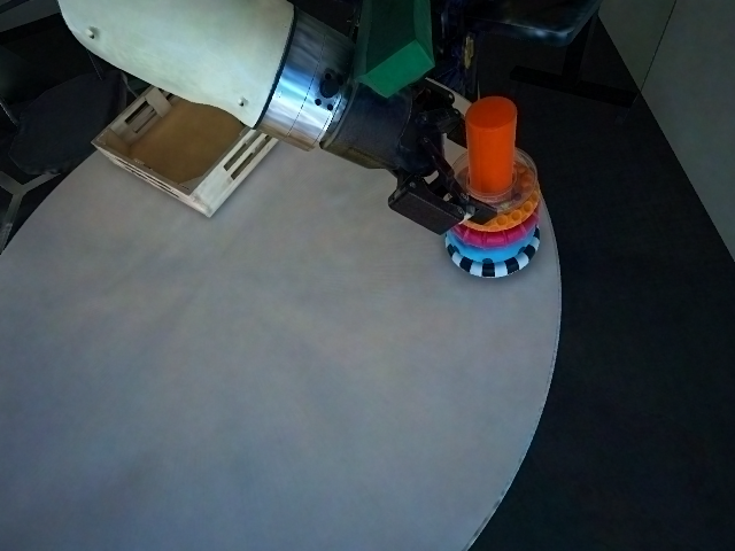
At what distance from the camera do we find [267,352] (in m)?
0.49

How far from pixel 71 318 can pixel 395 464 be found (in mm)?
530

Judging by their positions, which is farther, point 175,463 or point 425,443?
point 175,463

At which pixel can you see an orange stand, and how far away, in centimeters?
[489, 130], 31.4 centimeters

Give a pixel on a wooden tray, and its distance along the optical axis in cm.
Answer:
(176, 154), 72.0 cm

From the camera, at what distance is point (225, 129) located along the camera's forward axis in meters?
0.72

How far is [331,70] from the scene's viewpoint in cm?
27.0

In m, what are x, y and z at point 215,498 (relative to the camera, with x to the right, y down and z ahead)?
(-0.162, 0.238, 0.426)

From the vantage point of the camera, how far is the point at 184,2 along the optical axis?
230 mm

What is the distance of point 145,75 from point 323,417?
350 mm

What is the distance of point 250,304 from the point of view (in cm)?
53.1

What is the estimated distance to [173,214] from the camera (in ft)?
2.15

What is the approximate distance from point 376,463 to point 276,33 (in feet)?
1.24

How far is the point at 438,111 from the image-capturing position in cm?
35.9

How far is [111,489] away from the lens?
0.46 metres

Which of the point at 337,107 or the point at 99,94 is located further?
the point at 99,94

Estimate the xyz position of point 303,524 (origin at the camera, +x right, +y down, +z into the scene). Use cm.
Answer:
(-6.3, 24.5, 39.3)

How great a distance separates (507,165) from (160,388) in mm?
479

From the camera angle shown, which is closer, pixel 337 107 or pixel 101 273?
pixel 337 107
